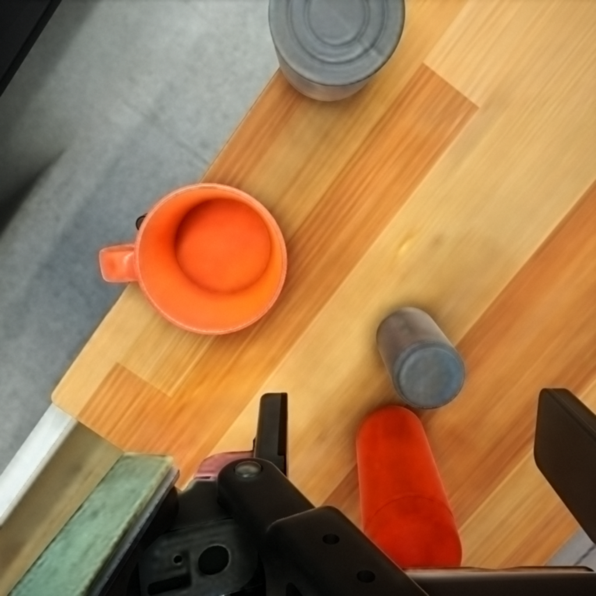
- Give the depth of the orange cup at (178, 247) relative to the camera.
- That's 10.8 inches.
- Can you tell how far the spot at pixel (196, 554) is from the camera?
- Roughly 4.3 inches.
- Compare the spot at pixel (524, 160) with the small grey cylinder at (432, 361): which one is closer to the camera?
- That would be the small grey cylinder at (432, 361).
- Is the spot at pixel (368, 470) out past 20 inches from the camera? Write 1 for yes and 0 for no.
- 0
- What distance separates the orange cup at (178, 247) from the spot at pixel (196, 554)?
- Just about 7.2 inches.
- Which of the spot at pixel (592, 378) or the spot at pixel (383, 510) is the shorter distance from the camera?
- The spot at pixel (383, 510) sits closer.
- Checking: how far is the spot at pixel (334, 92) from my camera right now?
- Close to 8.9 inches.
